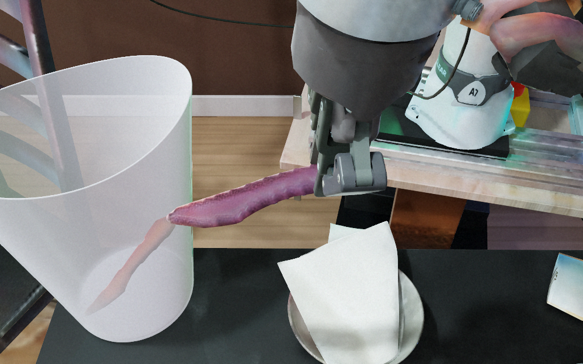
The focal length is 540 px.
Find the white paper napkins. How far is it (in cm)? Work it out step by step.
Location: (352, 311)
Endpoints: (292, 295), (398, 292)
Size in pixels = √((398 − 292)² + (295 − 292)²) = 106 px
True size ≈ 13.7 cm
Depth = focal length × true size / size in pixels = 540 × 13.7 / 106 = 69.8 cm
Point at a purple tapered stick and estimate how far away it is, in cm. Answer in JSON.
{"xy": [238, 205], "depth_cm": 43.6}
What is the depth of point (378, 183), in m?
0.303
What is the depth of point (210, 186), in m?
1.918
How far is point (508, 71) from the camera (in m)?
0.272
